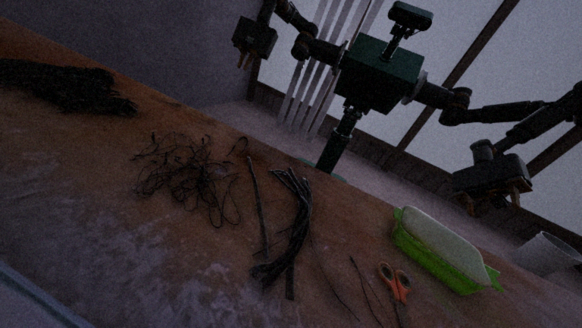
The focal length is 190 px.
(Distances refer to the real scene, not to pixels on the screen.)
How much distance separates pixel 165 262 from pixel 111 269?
0.055 meters

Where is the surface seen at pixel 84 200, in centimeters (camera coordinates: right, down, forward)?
(-31.1, 5.5, 28.4)

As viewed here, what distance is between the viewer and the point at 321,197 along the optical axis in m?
0.472

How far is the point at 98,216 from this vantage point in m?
0.274

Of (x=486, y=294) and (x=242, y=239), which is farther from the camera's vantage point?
(x=486, y=294)

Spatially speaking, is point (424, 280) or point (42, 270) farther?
point (424, 280)

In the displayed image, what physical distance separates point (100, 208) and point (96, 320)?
0.155m

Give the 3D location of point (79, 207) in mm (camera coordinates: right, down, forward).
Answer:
(-308, 63, 274)

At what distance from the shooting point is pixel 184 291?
23.7cm

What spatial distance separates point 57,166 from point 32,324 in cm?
27.8

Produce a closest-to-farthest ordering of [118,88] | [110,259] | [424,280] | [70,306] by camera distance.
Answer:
[70,306] → [110,259] → [424,280] → [118,88]

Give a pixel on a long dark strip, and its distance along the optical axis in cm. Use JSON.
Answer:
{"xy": [256, 189], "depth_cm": 41.8}

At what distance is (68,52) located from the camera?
0.664 metres

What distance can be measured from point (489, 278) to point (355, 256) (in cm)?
24.8

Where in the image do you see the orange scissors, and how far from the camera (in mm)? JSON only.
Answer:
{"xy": [395, 282], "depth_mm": 338}

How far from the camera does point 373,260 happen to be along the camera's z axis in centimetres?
36.8

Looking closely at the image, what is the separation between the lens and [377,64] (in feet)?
2.711

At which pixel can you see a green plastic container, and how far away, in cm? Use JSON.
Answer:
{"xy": [411, 250], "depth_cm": 39.4}

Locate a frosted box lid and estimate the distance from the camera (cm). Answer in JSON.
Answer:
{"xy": [462, 260], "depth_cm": 36.7}

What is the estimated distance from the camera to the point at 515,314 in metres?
0.373

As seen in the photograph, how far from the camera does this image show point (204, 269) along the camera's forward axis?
0.262 m
